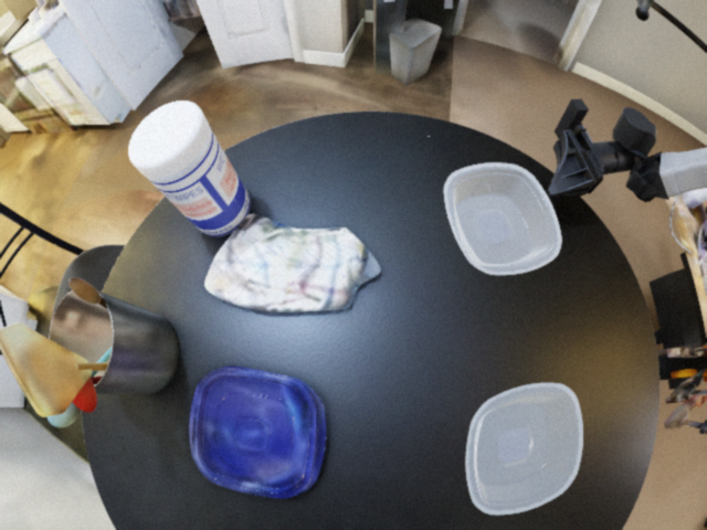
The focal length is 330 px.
1. Compute the depth of the blue lid at (262, 420) in camera coordinates. Measure in millimeters. Just the number.
399
2. So how far away from us is the spot at (318, 18) in this picture? Measure in millimeters. Just the number.
1364
3. How far is the white checked cloth at (267, 281) located from the clear lunchbox at (507, 208)? Measure in millimeters. Just the number.
399
4. Find the depth of the brown wooden spatula at (44, 385). Measure in millimeters. Just the number.
177
